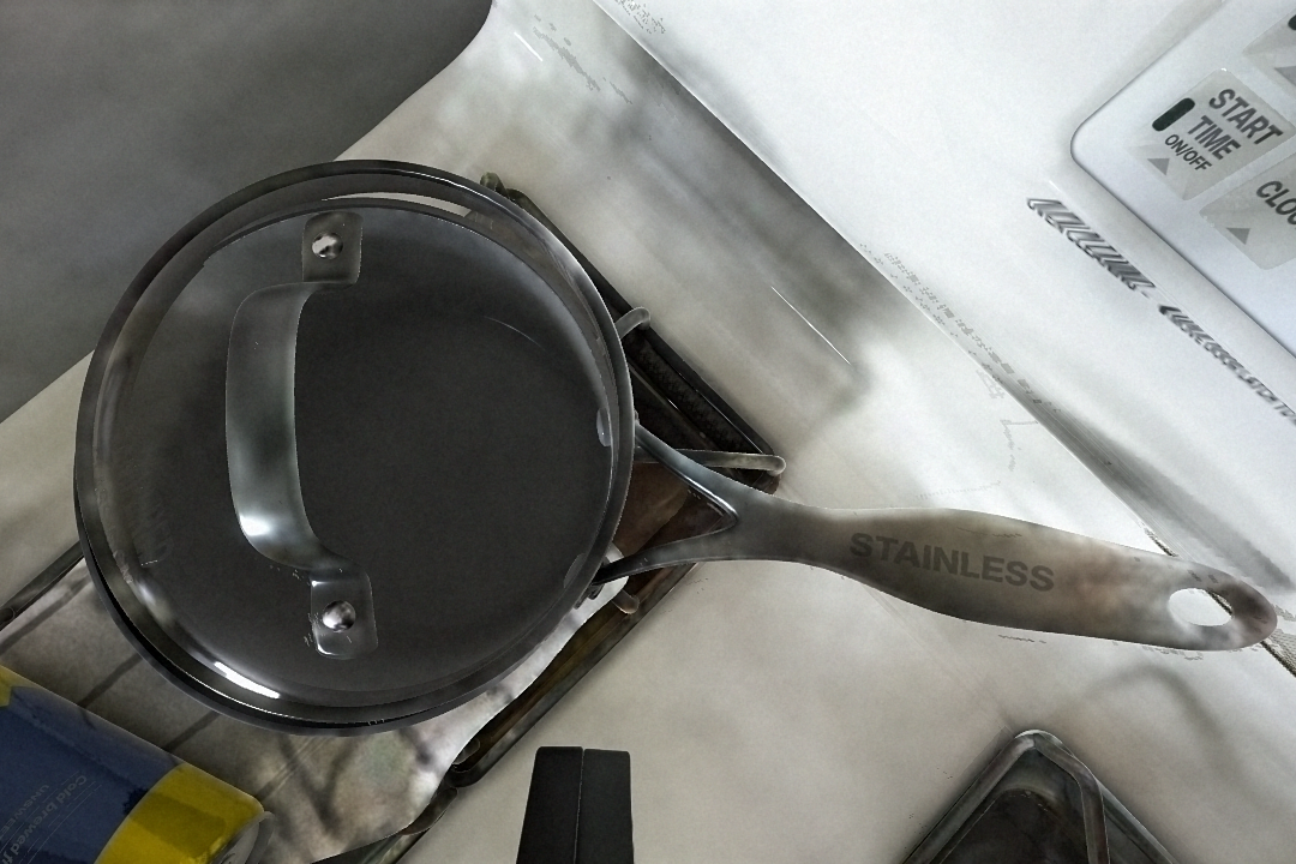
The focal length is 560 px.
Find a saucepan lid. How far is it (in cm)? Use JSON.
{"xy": [358, 425], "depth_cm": 15.5}
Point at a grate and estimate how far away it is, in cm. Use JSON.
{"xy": [1074, 771], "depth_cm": 25.0}
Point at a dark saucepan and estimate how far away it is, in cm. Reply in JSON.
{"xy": [1126, 600], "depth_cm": 13.8}
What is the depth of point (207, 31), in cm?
24.9
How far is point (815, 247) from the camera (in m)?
0.255
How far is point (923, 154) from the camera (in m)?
0.141
